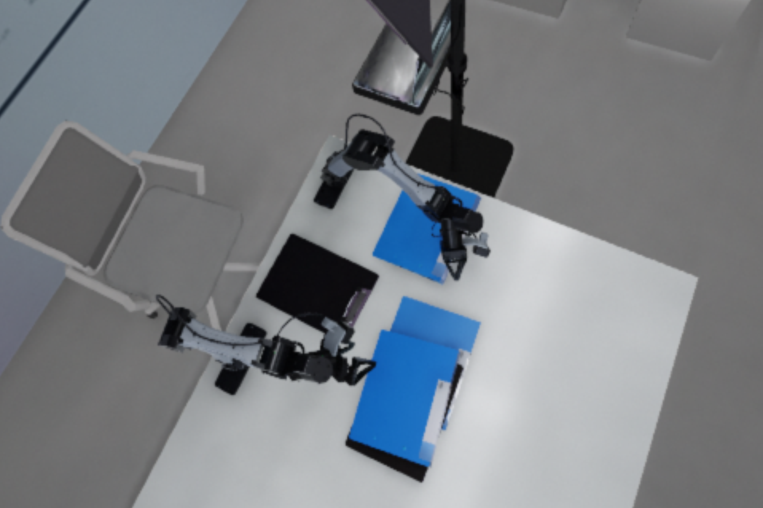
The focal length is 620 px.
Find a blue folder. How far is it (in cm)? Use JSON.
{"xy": [457, 327], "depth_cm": 174.2}
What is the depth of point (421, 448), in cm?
159.3
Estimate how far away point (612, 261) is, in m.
1.77
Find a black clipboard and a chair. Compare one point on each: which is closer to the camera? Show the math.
Black clipboard: pixel (295, 266), depth ≈ 189.5 cm
Chair: pixel (166, 234), depth ≈ 234.2 cm
Compare the depths: 189.5 < 234.2
Closer to the camera: black clipboard
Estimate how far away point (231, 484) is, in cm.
167.1
